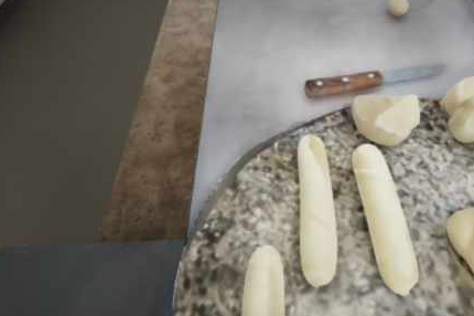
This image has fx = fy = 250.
(1) What does the cream dough roll near (x=370, y=178) measure lengthwise? Use inches. Number only.
Solution: 4.4
(2) which is nearer, the knife near (x=324, y=84) or the cream dough roll near (x=370, y=178)
Solution: cream dough roll
(3) Is the cream dough roll near (x=370, y=178) more than 2 inches in width?
Solution: no
